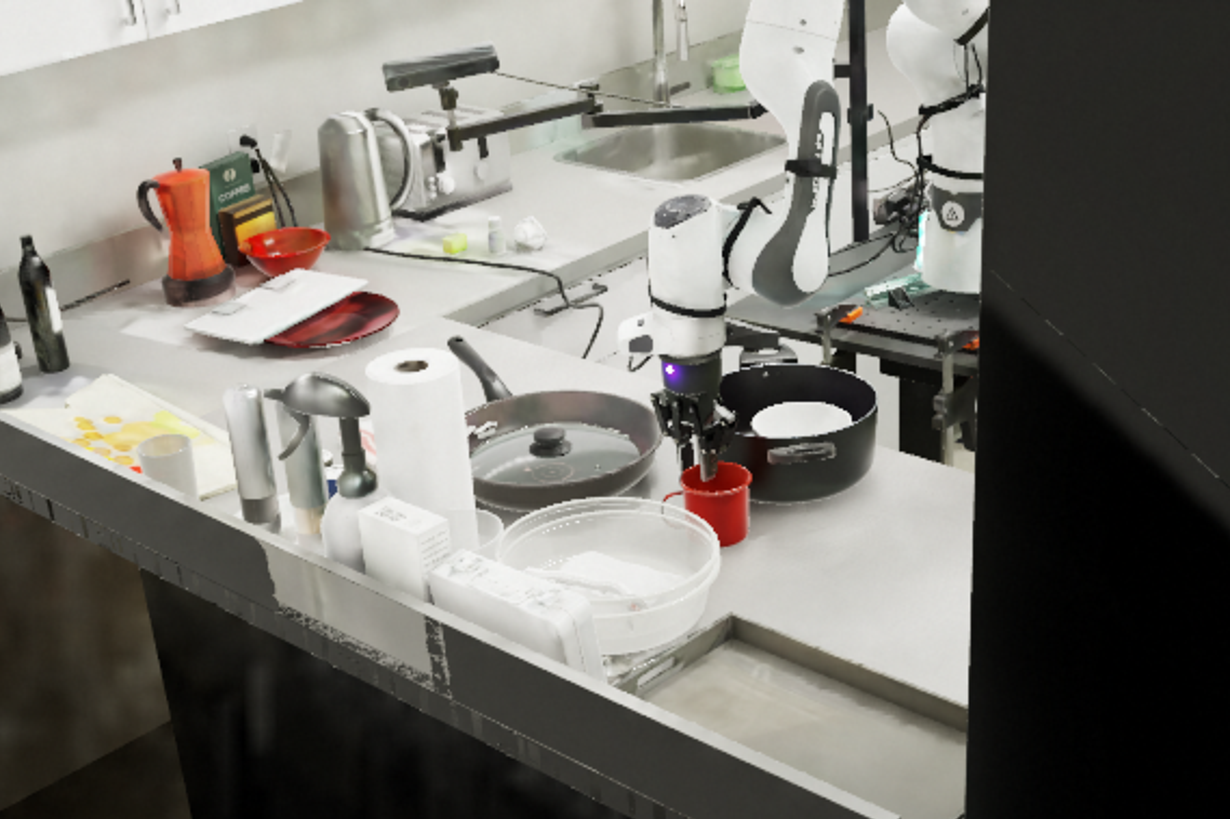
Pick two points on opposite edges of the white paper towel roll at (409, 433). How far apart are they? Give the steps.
Real span ~ 10.9 cm
Opposite edges: (374, 438), (466, 427)
Apparent span = sqrt((466 - 374)**2 + (438 - 427)**2) = 93 px
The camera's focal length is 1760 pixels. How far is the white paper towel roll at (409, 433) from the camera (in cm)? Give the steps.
Distance = focal length * real span / apparent span = 1760 * 10.9 / 93 = 206.3 cm
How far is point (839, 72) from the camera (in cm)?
275.0
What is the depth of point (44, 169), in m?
3.09
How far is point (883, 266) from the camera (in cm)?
274.7
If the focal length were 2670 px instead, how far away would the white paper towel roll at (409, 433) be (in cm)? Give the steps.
Distance = focal length * real span / apparent span = 2670 * 10.9 / 93 = 312.9 cm
